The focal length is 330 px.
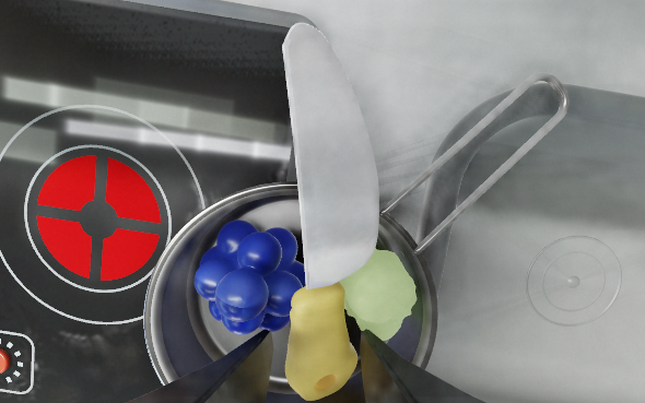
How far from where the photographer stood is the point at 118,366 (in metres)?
0.146

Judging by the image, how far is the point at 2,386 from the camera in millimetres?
148

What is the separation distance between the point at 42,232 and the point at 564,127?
22.3 centimetres

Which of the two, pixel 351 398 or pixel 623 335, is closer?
pixel 351 398

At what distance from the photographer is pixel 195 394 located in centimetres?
6.1

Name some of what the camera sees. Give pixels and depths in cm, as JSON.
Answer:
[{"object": "blue toy grapes", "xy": [256, 279], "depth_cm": 10.7}, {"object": "toy knife", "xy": [324, 86], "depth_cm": 8.2}]

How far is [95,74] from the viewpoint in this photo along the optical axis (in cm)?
13.1

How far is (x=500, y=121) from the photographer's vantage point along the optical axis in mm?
128

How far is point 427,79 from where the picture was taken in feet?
0.436

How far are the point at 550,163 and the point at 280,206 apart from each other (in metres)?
0.162

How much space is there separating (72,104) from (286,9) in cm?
9.2

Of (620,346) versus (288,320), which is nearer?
(288,320)

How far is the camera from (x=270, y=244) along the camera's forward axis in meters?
0.114

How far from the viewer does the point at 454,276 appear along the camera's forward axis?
0.686ft

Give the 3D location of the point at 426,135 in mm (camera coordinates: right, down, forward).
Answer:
(43, -26, 135)

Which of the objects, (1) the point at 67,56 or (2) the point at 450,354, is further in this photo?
(2) the point at 450,354

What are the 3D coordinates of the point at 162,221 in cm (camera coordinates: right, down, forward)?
(-6.6, 0.8, 13.8)

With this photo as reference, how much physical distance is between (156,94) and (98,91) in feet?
0.074
